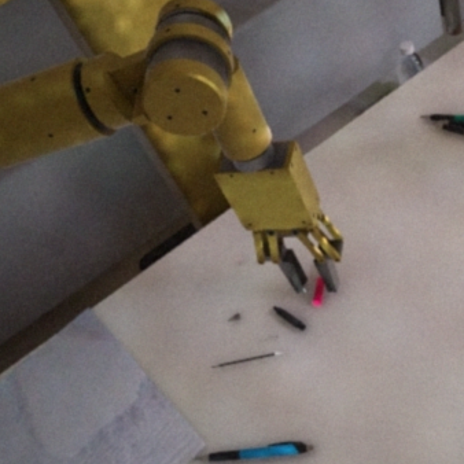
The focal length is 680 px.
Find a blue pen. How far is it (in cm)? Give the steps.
Location: (283, 446)
Edges: (195, 458), (312, 445)
Span in pixels = √((312 - 195)² + (458 - 445)²) = 118 px
Physical span ≈ 13.7 cm
Distance = focal length × physical span / span in pixels = 680 × 13.7 / 118 = 78.9 cm
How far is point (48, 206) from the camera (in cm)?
123.1
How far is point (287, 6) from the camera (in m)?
1.30
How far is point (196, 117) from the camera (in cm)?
51.6
